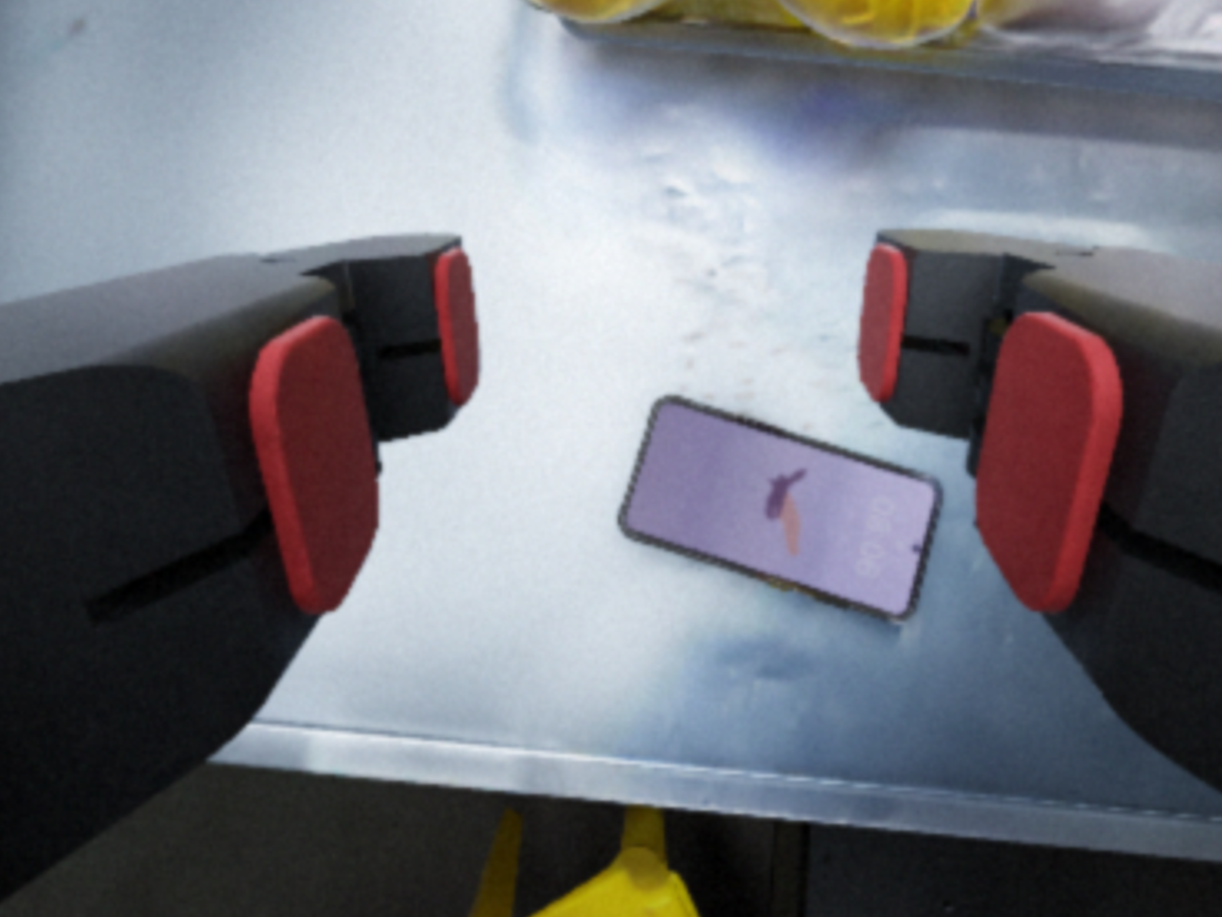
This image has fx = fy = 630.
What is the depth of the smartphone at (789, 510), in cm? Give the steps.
Real span: about 16.6 cm
Edge pixels: (634, 463), (929, 554)
Span in pixels = sqrt((929 - 634)^2 + (554 - 463)^2) = 309 px
Depth = focal length * real span / span in pixels = 630 * 16.6 / 309 = 33.8 cm
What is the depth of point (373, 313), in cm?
12.4
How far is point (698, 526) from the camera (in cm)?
33.9
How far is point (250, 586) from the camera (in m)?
0.06
